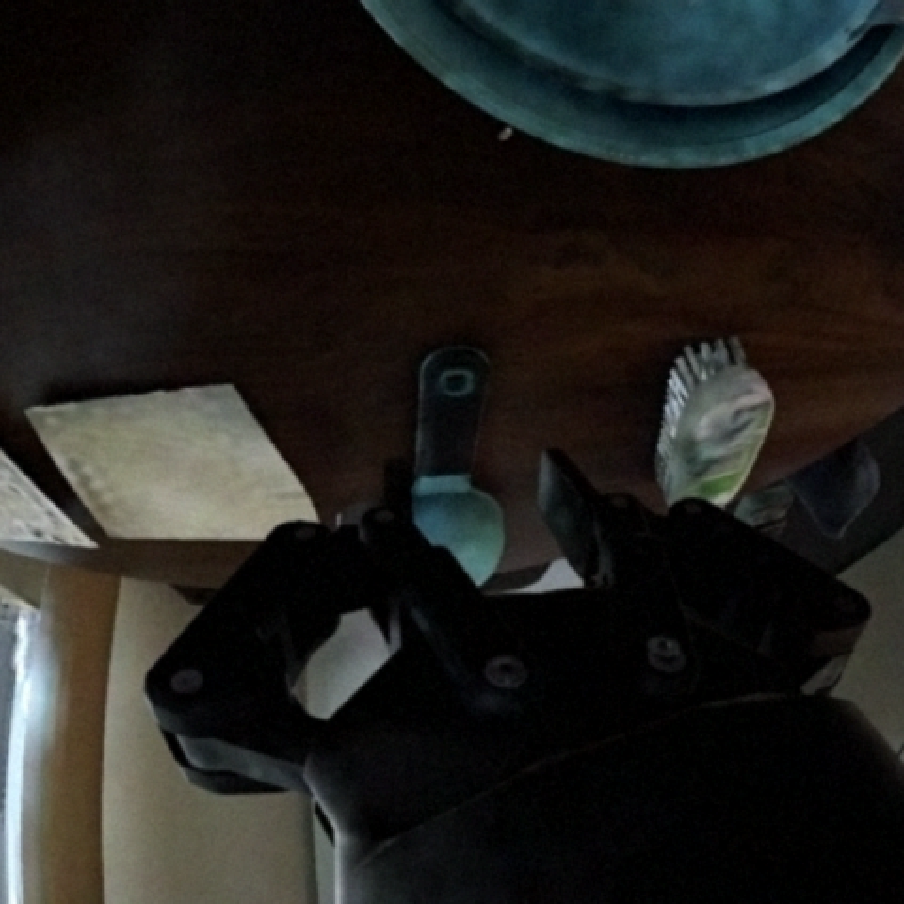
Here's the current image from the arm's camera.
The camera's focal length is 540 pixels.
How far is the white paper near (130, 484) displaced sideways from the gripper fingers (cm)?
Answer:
left by 14.4
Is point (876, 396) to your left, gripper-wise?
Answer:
no
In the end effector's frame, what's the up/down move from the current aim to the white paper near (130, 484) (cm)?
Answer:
down by 2.5
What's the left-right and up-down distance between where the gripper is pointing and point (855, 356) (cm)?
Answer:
right by 18.1, up by 4.3
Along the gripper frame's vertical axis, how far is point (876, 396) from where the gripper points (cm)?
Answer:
up by 2.1
